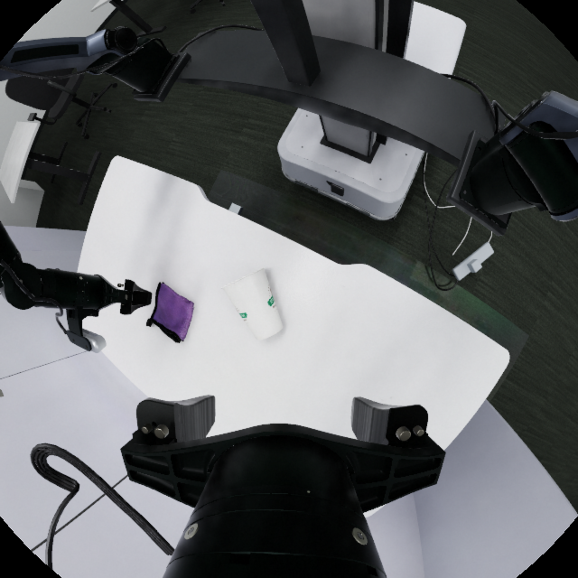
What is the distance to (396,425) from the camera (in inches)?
4.12

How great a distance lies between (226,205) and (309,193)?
1.499ft

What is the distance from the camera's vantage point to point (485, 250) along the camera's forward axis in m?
0.97

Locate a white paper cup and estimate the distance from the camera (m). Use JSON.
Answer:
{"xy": [252, 295], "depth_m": 0.429}

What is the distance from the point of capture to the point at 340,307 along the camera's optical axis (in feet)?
1.53

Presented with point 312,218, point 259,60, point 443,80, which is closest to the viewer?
point 443,80

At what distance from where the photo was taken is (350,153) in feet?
2.46

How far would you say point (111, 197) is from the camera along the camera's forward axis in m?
0.59

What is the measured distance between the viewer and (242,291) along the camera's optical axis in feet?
1.39

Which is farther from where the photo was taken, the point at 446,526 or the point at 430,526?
the point at 430,526

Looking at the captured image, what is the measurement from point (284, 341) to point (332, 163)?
2.005 feet

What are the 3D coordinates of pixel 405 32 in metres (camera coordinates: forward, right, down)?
(0.237, 0.198, -0.438)

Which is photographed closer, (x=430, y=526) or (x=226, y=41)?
(x=226, y=41)

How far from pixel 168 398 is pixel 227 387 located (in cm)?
20.7

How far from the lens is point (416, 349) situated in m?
0.44

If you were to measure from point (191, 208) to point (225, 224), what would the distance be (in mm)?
103

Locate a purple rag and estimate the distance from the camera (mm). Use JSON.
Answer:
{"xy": [172, 313], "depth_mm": 540}

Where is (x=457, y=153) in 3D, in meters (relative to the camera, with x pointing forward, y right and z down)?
(0.254, 0.227, -0.182)

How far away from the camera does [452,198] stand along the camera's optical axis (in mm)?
256
